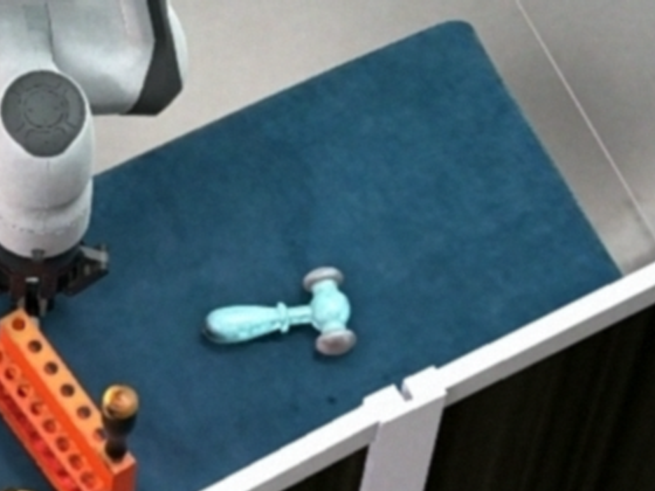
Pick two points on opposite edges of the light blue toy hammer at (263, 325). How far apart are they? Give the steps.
True span: about 12.3 cm
Edge pixels: (211, 338), (349, 306)
Span in the image = sqrt((349 - 211)^2 + (338 - 306)^2) = 142 px
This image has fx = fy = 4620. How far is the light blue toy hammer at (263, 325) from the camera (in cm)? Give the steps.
Depth = focal length * true span / span in the image = 4620 * 12.3 / 142 = 400.2 cm
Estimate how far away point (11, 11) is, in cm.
377.6
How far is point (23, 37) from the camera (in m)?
3.75
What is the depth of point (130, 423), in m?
3.77
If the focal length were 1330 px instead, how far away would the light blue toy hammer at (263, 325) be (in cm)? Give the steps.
Depth = focal length * true span / span in the image = 1330 * 12.3 / 142 = 115.2 cm
